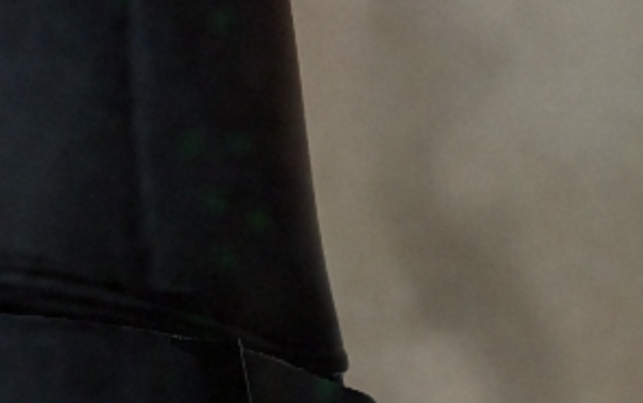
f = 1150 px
[request] Which sits closer to the camera, the spot at pixel (536,49) or the spot at pixel (213,117), in this frame?
[reply] the spot at pixel (213,117)
[request] Taking the spot at pixel (158,228) as the reference, how far behind it is the spot at pixel (324,180) in depth, in centimeters? A rough figure will do.
[reply] approx. 18 cm
[request] how about the spot at pixel (27,40), is it farther than 22 cm from the camera
Yes or no?
[reply] no
[request] how far between the spot at pixel (536,49) and the spot at pixel (27,40)
In centimeters, please. A rough figure will do.
[reply] approx. 21 cm
[request] Please tell me the depth of the spot at pixel (410,110) as seen from the camera. In centimeters, please. A rough figure will do.
[reply] approx. 30 cm
[request] I need to know: is the spot at pixel (517,169) over 20 cm from the camera? Yes or no?
[reply] yes
[request] how far the spot at pixel (324,180) from the spot at pixel (517,169)
In centimeters, please. A rough figure will do.
[reply] approx. 5 cm
